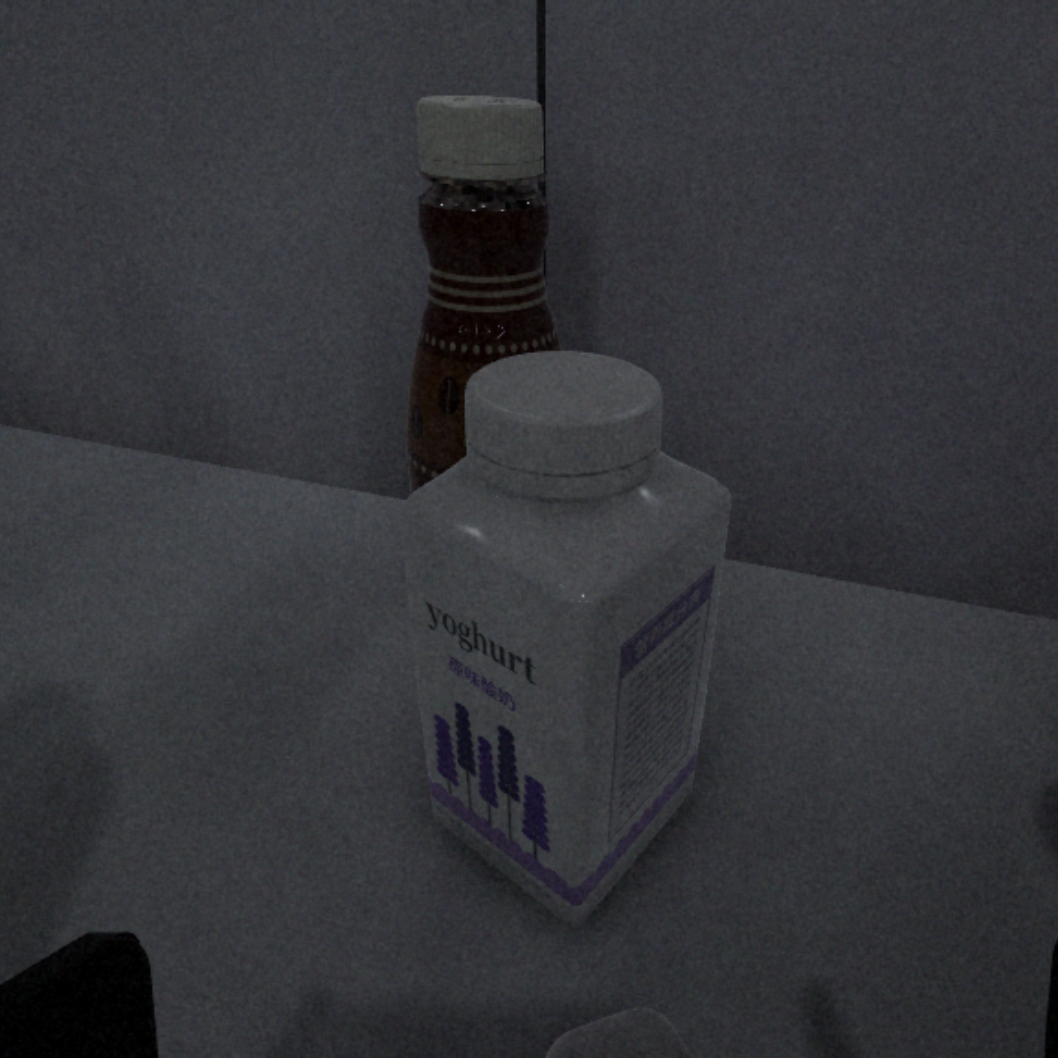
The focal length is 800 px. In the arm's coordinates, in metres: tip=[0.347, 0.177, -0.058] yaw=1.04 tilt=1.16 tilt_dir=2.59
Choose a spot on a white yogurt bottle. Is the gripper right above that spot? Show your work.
White yogurt bottle: at (507, 614)
Where the gripper would land: (596, 1055)
Gap right in the picture ≈ -0.018 m
Gap up in the picture ≈ 0.072 m
Picture right, in the arm's axes = (cos(yaw), sin(yaw)) = (cos(1.04), sin(1.04)) = (0.506, 0.862)
Picture up, in the arm's axes = (-sin(yaw), cos(yaw)) = (-0.862, 0.506)
Move = gap right × picture right + gap up × picture up = -0.018 × (0.506, 0.862) + 0.072 × (-0.862, 0.506) = (-0.071, 0.021) m
Target = tip + move = (0.347, 0.177) + (-0.071, 0.021) = (0.276, 0.198) m
Length of the move = √((-0.071)² + 0.021²) = 0.074 m
Lined up (within 0.02 m)? 0.074 ≥ 0.02, so no
